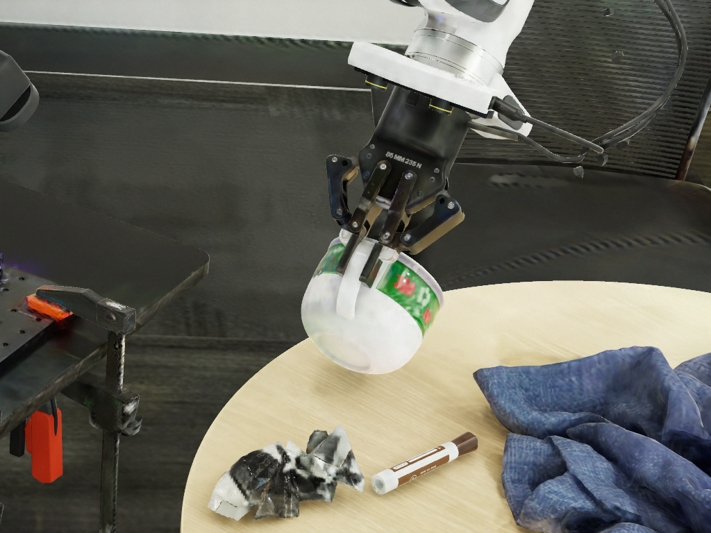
Q: The brown white marker at (385,478) is how far from the spot at (562,434), in metres? A rough figure will do.
A: They're about 0.2 m apart.
Q: Verify: the spot at (132,531) has smaller depth from the camera than the spot at (562,434). Return a boolean.
A: False
Q: i need the depth for the spot at (438,90)
[metres] A rough figure will do.
A: I'd estimate 1.8 m.
Q: Camera-wise, the spot at (575,237) or the brown white marker at (385,478), which is closer?
A: The brown white marker at (385,478) sits closer.
Q: How far from the camera would you say the spot at (650,428) is, in metres? A rough figure will do.
A: I'd estimate 1.9 m.
